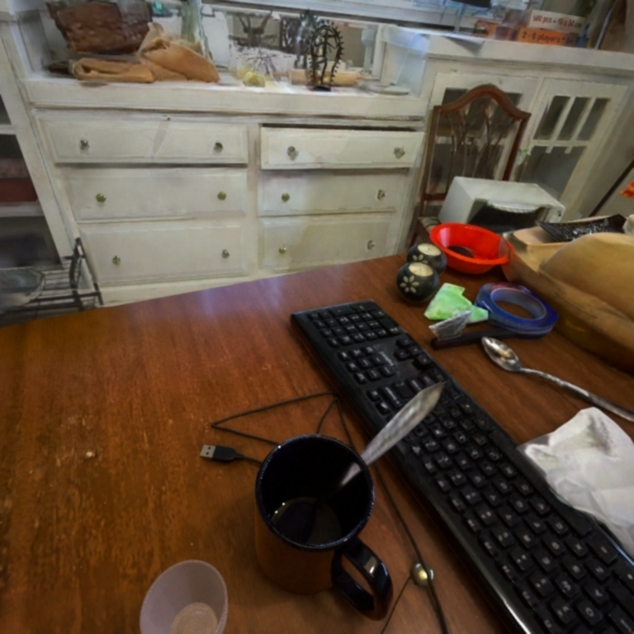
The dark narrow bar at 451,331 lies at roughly 52.8 cm from the camera.
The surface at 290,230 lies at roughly 178.0 cm from the camera.
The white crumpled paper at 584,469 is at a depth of 38.8 cm.
